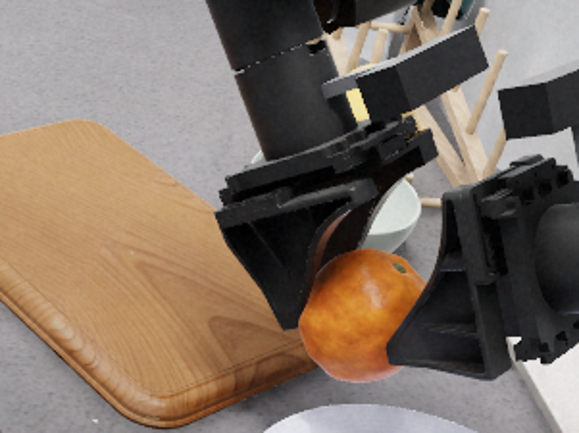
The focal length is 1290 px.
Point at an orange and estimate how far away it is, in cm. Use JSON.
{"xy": [337, 326], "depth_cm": 74.0}
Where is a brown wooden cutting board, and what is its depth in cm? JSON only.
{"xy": [202, 351], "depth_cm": 87.1}
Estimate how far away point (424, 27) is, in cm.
126.4
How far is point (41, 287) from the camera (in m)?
0.899
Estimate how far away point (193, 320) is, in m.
0.899
